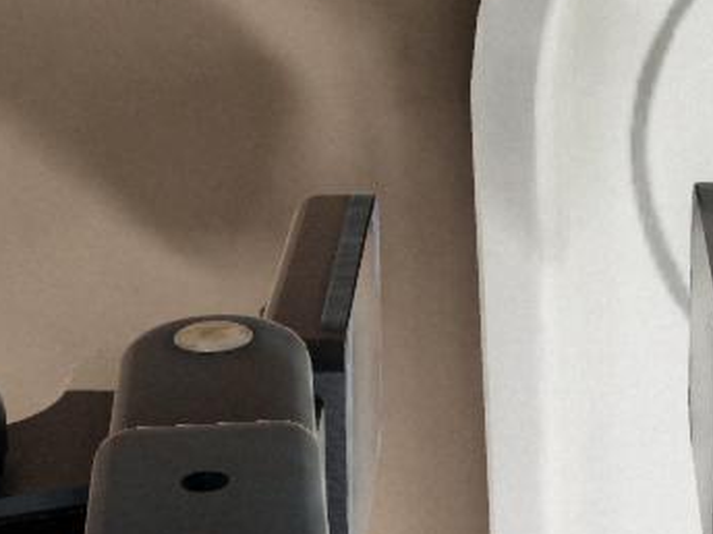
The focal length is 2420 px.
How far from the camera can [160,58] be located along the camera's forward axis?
0.192 metres

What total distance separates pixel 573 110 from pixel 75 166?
0.041m

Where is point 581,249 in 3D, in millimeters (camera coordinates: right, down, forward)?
(19, -1, 207)

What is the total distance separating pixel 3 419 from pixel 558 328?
67 millimetres

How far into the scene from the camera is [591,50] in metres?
0.197

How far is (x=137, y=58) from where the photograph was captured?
0.192m

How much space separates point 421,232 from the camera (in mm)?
208

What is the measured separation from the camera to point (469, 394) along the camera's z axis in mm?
219

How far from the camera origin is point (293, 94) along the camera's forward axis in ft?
0.646

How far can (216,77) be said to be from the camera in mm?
194

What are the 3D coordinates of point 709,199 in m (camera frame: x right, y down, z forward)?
(0.027, -0.005, 0.185)

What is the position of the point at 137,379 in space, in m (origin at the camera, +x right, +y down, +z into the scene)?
(-0.013, 0.007, 0.146)

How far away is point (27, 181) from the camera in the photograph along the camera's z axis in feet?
0.640

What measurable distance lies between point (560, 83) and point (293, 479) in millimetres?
77

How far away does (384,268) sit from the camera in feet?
0.684

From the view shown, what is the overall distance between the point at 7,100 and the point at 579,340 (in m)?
0.055
